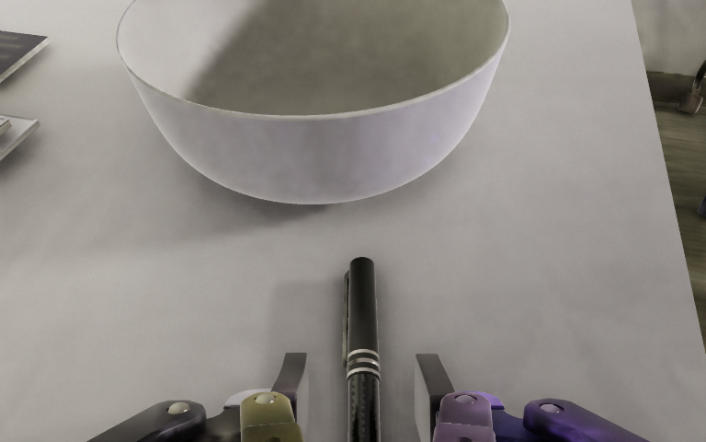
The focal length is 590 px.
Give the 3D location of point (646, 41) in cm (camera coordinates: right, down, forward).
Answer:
(88.5, -53.9, 176.7)

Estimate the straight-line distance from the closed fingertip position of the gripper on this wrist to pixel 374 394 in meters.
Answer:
0.006

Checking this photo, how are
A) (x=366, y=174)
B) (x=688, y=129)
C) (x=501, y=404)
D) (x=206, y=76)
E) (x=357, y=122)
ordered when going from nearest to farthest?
(x=501, y=404) < (x=357, y=122) < (x=366, y=174) < (x=206, y=76) < (x=688, y=129)

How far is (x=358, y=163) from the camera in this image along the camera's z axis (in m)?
0.219

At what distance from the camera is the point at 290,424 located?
0.116 m

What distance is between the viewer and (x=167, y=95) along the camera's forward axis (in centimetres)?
20.9

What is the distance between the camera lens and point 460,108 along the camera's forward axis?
0.740 feet

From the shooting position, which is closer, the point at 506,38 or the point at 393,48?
the point at 506,38

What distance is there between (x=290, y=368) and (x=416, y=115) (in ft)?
0.325

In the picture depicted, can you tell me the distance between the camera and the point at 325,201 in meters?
0.241

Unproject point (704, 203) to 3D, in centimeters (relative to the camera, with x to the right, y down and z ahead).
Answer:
(87.5, -4.5, 145.9)

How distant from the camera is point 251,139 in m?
0.208

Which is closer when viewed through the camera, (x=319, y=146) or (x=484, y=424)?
(x=484, y=424)

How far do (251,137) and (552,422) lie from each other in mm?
134

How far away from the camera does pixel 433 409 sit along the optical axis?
0.147 meters

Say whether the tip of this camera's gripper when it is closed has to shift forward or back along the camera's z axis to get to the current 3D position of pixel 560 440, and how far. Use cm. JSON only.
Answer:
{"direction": "back", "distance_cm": 6.1}

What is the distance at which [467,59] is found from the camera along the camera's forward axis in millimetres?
295

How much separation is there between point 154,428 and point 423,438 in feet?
0.244

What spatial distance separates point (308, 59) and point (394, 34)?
0.171 feet

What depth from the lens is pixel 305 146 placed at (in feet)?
0.683

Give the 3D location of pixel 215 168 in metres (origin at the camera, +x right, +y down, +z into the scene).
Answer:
(-0.055, -0.021, 0.233)

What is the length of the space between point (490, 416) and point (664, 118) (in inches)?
76.64

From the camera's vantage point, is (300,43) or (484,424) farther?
(300,43)

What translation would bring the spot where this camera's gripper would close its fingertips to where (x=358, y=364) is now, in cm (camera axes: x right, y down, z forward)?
(-0.1, -0.4, 0.9)

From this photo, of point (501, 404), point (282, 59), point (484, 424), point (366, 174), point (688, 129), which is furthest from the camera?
point (688, 129)

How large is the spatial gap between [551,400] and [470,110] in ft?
0.431

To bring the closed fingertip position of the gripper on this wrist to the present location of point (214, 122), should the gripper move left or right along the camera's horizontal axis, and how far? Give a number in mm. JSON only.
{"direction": "left", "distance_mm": 52}
